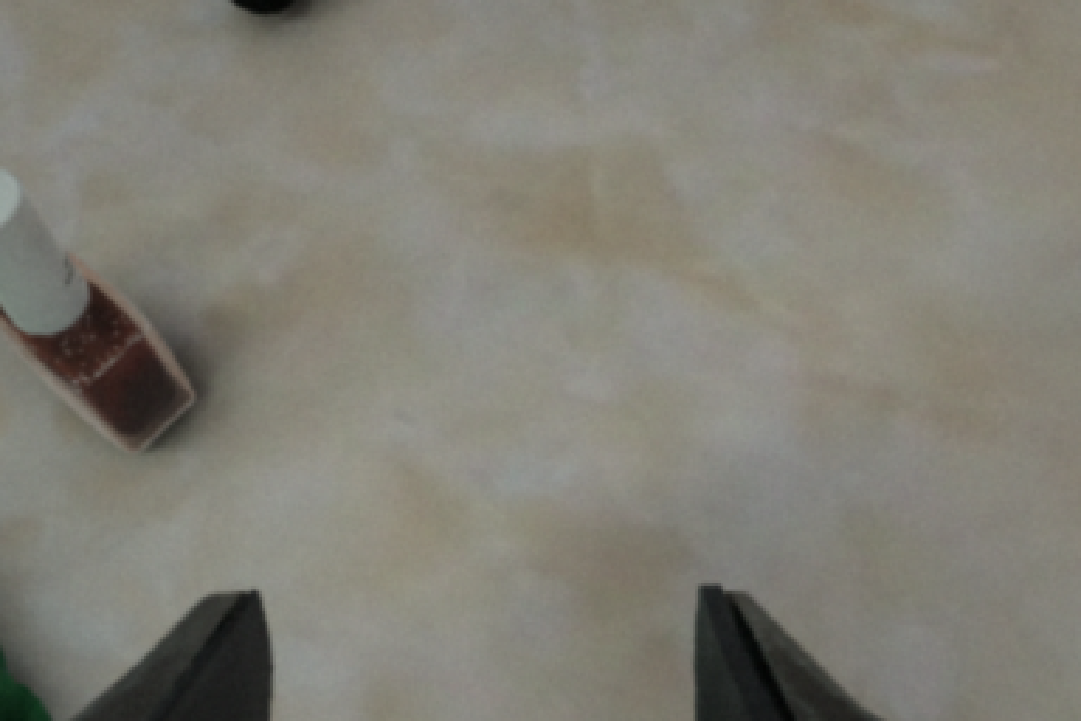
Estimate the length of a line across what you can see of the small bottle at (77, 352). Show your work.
Actual size ≈ 2.2 cm
Endpoints: (47, 383), (129, 301)
Size in the image = √((129 - 47)² + (383 - 301)²) = 116 px
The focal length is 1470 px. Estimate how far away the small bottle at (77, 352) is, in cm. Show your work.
Depth = focal length × actual size / size in the image = 1470 × 2.2 / 116 = 27.9 cm
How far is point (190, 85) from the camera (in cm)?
34.3
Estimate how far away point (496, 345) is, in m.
0.30
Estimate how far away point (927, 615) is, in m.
0.27
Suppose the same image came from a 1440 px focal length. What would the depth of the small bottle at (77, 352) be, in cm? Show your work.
Depth = focal length × actual size / size in the image = 1440 × 2.2 / 116 = 27.3 cm
